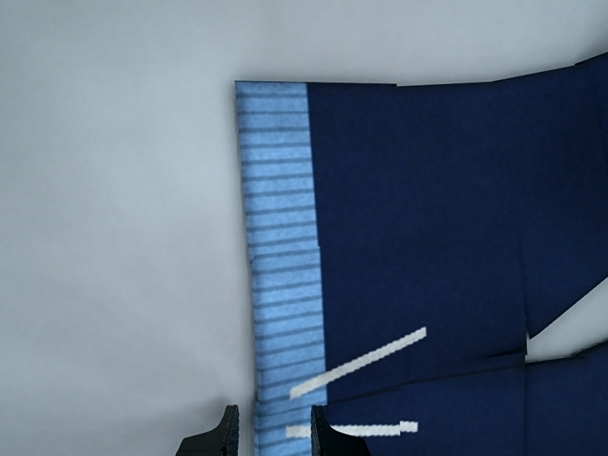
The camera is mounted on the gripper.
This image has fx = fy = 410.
move needed by the fingertips to reach the spot at pixel (563, 11), gripper frame
(in centimetres) Answer in JSON. Positive means left and up and forward.
Answer:
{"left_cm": -17.3, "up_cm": 21.0, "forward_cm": 7.0}
Fingertips: closer than 9.6 cm to the spot at pixel (362, 388)? Answer in JSON.
Answer:
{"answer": true}
